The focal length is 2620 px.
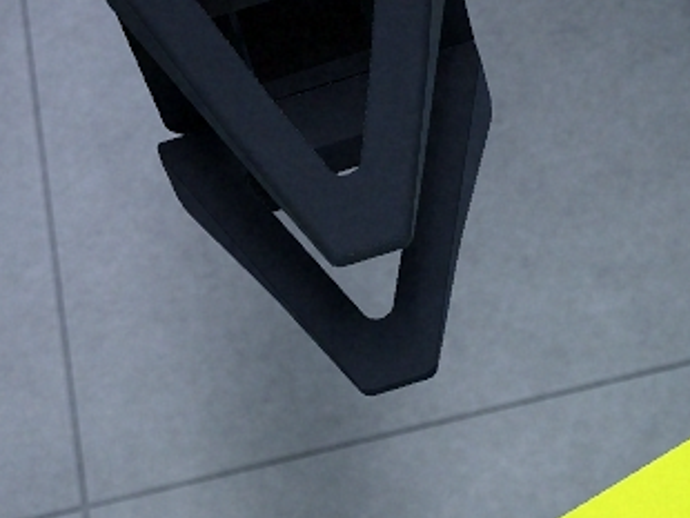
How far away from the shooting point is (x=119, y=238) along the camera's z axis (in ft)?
4.721

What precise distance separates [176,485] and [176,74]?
0.891 meters

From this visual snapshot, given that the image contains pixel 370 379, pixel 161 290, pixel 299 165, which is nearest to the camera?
pixel 299 165

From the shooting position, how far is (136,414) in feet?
4.508

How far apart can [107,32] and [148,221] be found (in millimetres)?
139

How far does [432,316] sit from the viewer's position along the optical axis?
19.42 inches

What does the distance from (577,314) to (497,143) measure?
0.121m

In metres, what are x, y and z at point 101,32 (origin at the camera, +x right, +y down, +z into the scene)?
(-0.141, -0.131, 1.522)

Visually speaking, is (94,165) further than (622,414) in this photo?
Yes

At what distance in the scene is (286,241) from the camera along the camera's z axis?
1.675 feet

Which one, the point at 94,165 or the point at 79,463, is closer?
the point at 79,463

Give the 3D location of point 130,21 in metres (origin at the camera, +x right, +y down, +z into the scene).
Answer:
(-0.039, -0.043, 0.478)

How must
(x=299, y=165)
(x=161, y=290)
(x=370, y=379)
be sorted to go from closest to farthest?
(x=299, y=165) < (x=370, y=379) < (x=161, y=290)

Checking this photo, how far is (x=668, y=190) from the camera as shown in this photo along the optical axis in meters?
1.389

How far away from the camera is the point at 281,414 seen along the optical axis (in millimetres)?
1358

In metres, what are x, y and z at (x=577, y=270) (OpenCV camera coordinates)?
(0.122, 0.006, 1.372)

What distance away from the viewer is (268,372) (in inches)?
54.07

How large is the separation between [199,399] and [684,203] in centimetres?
27.6

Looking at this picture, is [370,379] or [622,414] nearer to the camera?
[370,379]

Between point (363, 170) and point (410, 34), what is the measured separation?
2.7 cm

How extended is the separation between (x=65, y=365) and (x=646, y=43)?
365mm

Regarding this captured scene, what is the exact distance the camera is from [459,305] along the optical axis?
1.374 m

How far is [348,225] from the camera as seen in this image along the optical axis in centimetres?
45.1
